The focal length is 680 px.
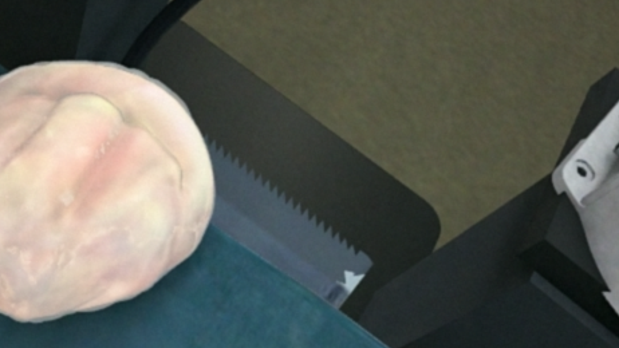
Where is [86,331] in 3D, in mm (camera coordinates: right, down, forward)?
(-106, 75, 319)

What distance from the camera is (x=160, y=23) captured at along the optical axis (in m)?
0.537

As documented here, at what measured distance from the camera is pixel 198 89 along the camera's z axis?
3.667 feet

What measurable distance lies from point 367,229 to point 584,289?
2.229ft

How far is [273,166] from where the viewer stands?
1.106 metres

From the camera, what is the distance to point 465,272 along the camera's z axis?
574mm

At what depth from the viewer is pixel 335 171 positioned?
45.42 inches

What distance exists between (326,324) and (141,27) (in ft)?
1.263

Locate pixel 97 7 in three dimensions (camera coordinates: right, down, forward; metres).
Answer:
(-0.165, -0.130, 0.516)

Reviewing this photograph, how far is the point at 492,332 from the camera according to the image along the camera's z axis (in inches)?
19.94

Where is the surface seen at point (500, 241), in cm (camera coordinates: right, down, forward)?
(14.9, 5.3, 55.5)

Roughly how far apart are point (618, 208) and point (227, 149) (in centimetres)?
72.2

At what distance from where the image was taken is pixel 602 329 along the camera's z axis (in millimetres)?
460

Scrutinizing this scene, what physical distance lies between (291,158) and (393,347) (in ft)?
1.869

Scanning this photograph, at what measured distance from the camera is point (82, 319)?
320 mm

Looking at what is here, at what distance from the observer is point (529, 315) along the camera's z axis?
0.475 meters

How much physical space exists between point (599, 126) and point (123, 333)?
369mm
